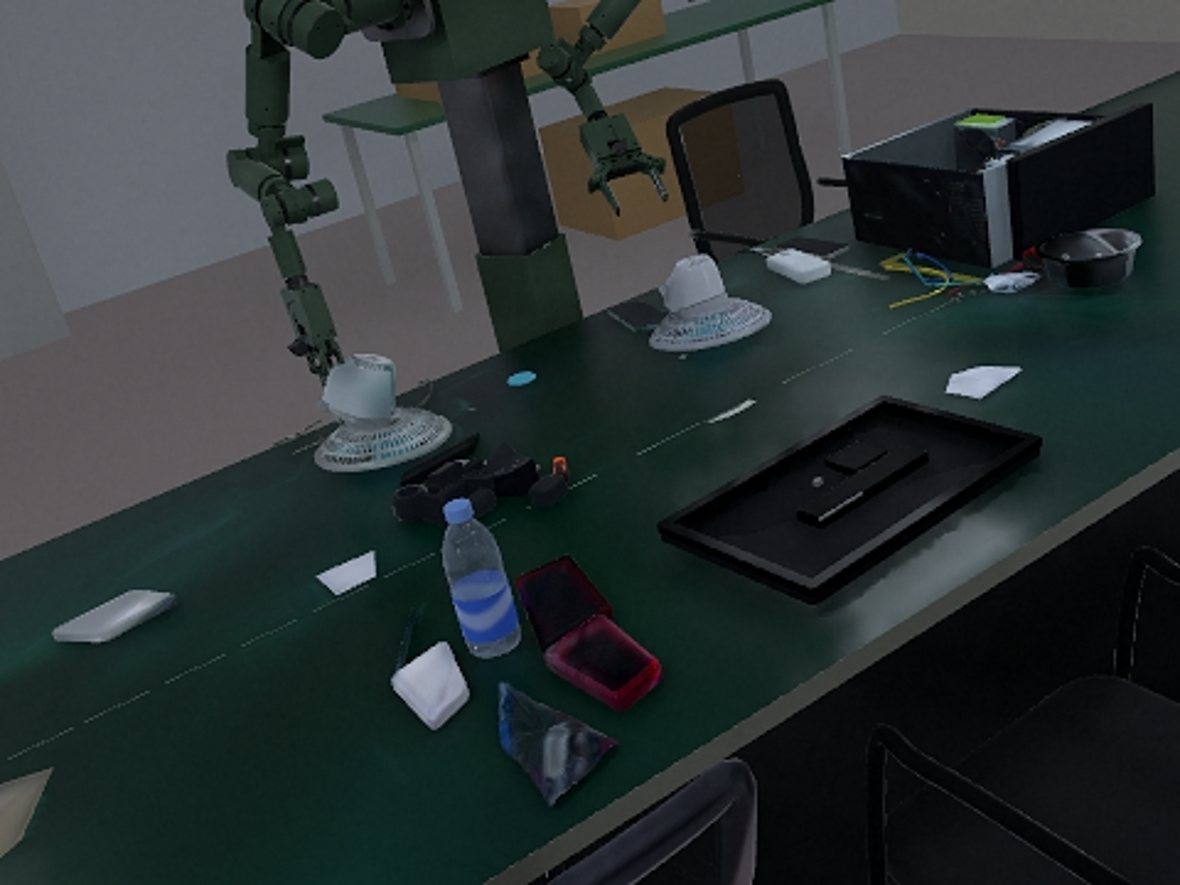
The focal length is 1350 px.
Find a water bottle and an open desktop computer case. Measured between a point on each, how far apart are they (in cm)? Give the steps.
Water bottle: at (487, 578), depth ≈ 158.4 cm
Open desktop computer case: at (915, 192), depth ≈ 259.2 cm
Gap across the image ≈ 93.9 cm
Depth gap = 259.2 - 158.4 = 100.8 cm
Straight-line distance = √(gap across the image² + depth gap²) = √(93.9² + 100.8²) = 137.8 cm
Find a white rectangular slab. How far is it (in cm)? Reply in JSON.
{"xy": [436, 677], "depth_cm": 158.3}
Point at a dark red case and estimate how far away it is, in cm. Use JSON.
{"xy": [608, 674], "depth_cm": 151.8}
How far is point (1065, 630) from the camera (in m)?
2.71
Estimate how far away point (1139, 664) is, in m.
2.58
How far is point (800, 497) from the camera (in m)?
1.82
